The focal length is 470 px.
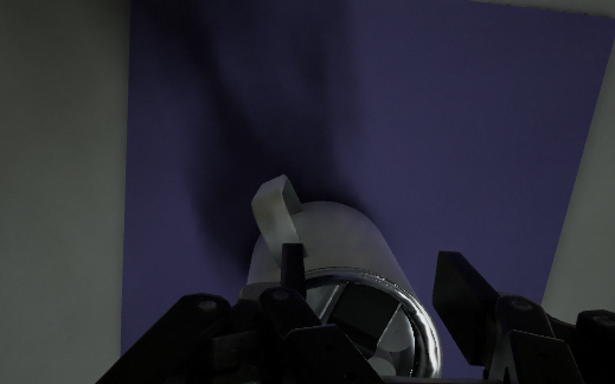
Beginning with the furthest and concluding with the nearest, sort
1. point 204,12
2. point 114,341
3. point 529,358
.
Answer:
point 114,341, point 204,12, point 529,358

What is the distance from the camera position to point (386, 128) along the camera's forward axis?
269 millimetres

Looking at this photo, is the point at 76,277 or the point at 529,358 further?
the point at 76,277

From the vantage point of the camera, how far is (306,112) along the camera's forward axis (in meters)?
0.265

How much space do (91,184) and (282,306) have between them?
0.202 meters

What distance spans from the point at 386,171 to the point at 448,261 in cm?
12.3

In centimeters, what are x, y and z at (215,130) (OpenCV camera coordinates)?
(-5.3, -3.5, 26.5)

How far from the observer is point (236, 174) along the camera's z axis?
27.2 cm

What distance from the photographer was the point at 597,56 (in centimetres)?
26.2

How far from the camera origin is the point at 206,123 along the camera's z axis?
264 mm

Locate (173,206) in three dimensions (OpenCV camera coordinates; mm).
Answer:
(-80, 9, 275)

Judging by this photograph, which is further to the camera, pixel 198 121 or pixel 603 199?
pixel 603 199

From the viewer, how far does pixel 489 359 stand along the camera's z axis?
129 millimetres

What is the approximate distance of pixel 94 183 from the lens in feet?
0.895

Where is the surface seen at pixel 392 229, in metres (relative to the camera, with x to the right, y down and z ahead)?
(0.051, 0.023, 0.285)

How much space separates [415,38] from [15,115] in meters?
0.228

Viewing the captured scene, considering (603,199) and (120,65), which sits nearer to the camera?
(120,65)

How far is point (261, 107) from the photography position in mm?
263

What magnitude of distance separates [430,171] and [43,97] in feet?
0.740

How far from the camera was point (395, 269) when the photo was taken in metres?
0.206

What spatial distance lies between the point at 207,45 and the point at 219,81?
0.065ft

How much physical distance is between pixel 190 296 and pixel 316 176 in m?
0.165

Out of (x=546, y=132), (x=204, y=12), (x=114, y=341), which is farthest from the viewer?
(x=114, y=341)
